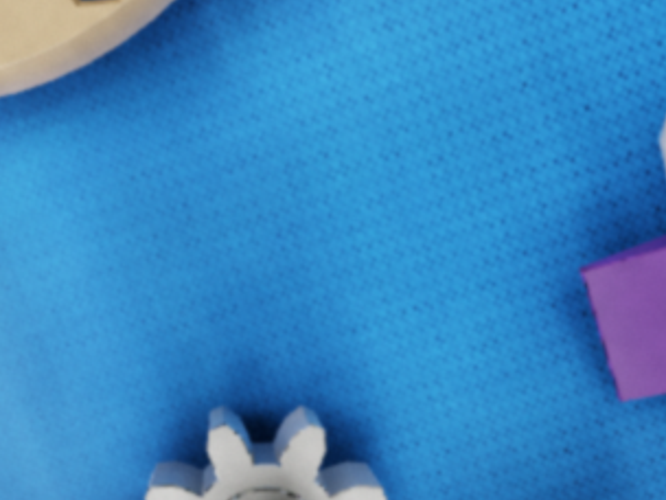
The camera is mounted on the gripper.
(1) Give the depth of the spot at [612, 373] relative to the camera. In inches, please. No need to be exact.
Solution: 5 in
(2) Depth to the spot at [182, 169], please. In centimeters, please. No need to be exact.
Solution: 12 cm
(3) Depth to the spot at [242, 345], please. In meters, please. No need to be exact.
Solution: 0.12 m
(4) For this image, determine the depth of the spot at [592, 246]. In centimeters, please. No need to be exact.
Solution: 13 cm
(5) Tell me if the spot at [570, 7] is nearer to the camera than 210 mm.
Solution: yes
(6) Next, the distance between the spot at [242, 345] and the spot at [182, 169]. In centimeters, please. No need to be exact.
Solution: 3 cm
